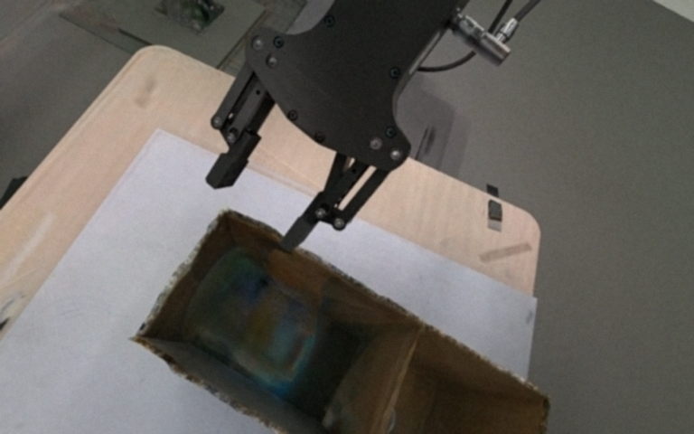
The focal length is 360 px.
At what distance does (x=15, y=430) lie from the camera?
29.4 centimetres

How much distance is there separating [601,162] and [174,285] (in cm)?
178.3

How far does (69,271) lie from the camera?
1.123 feet

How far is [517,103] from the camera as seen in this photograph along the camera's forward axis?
1.523 metres

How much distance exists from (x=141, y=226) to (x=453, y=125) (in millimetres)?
1258

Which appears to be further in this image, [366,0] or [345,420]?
[345,420]

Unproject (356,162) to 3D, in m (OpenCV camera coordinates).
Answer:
(0.004, -0.025, 0.166)

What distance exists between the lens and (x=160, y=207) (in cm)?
38.3

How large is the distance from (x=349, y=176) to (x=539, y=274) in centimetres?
129.1

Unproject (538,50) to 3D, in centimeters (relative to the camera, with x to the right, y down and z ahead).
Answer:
(89.9, -78.4, 168.2)

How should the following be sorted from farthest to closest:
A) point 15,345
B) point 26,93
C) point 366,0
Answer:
point 26,93 → point 15,345 → point 366,0

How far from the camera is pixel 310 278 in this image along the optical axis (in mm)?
281

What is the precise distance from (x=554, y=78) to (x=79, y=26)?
1.887m

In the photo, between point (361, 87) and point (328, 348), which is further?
point (328, 348)

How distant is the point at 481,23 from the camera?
165.4 cm

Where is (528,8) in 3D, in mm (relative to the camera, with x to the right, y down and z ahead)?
(76, -88, 150)

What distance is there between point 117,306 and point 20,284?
0.305 feet

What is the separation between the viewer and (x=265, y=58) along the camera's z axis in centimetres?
16.2

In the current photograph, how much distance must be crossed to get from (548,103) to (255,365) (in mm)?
1688

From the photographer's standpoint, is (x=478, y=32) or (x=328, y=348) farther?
(x=328, y=348)

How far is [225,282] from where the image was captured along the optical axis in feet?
1.111

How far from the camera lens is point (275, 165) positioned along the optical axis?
1.451 ft

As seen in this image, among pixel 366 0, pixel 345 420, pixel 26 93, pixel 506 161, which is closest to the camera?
pixel 366 0
